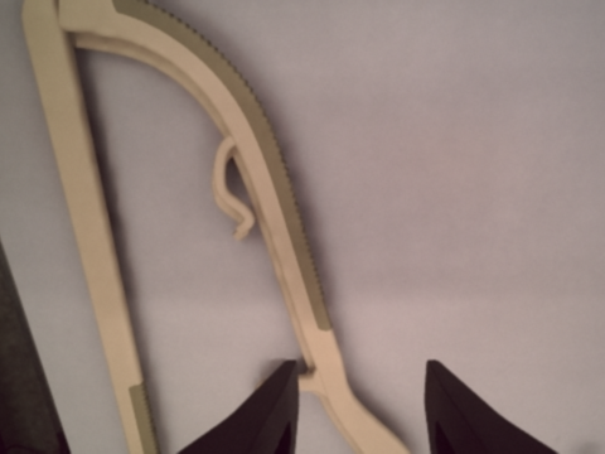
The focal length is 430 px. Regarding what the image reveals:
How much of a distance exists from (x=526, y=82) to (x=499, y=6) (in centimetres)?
2.3

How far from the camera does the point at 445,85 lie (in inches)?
5.04

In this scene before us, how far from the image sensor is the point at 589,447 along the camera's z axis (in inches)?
6.87

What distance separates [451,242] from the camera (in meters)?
0.147

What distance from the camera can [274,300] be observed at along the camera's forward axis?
0.163 meters

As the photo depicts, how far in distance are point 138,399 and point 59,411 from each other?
46 millimetres

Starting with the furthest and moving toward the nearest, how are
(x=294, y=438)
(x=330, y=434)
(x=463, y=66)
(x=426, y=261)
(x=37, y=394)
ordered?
(x=37, y=394) → (x=330, y=434) → (x=426, y=261) → (x=463, y=66) → (x=294, y=438)

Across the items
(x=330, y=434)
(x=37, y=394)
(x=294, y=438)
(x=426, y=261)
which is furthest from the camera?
(x=37, y=394)

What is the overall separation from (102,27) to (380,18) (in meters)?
0.078

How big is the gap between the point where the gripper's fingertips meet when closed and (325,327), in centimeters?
4.1

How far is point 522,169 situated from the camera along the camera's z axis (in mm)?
135

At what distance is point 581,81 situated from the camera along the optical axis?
0.123m

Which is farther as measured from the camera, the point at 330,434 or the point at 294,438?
the point at 330,434

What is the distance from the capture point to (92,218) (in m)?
0.147

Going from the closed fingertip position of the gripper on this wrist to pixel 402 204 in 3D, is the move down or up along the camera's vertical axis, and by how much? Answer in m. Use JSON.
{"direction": "up", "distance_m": 0.048}

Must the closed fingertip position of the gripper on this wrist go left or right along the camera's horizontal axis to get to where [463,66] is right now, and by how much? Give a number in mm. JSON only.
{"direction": "right", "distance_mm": 33}

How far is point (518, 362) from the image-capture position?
0.162m

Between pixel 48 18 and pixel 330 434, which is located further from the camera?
pixel 330 434

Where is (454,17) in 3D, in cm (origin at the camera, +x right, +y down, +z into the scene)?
(4.4, -6.1, 12.1)

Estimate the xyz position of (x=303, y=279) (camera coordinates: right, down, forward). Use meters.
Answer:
(0.001, 0.018, 0.146)

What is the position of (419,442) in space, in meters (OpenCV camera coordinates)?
(0.051, 0.093, 0.182)

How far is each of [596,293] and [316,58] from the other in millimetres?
129

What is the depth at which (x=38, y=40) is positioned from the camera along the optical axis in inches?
5.05

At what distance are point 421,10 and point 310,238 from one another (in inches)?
3.15

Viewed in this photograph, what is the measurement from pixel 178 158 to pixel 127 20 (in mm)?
42

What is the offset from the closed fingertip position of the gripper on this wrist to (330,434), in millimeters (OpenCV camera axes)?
(-3, 50, 73)

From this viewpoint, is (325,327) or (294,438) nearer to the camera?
(294,438)
